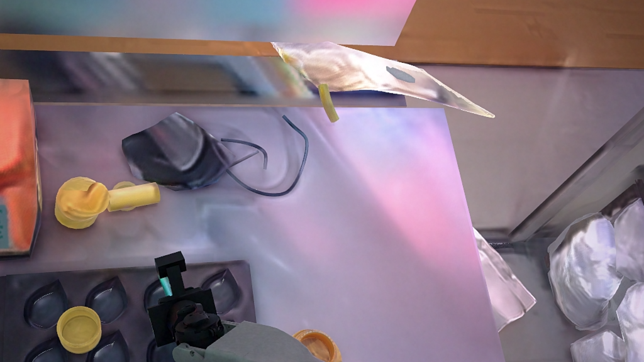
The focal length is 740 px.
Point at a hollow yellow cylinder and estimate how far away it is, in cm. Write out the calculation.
Pixel: (82, 327)
Edge pixels: (72, 308), (87, 351)
Span in pixels = √((87 − 72)² + (351 − 308)²) = 46 px
Physical span ≈ 7.6 cm
Distance from the camera = focal length × physical span ÷ span in pixels = 740 × 7.6 ÷ 46 = 122.3 cm
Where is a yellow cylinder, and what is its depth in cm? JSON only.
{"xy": [133, 195], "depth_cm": 135.7}
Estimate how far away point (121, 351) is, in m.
1.262
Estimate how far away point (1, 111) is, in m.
1.316
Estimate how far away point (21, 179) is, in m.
1.273
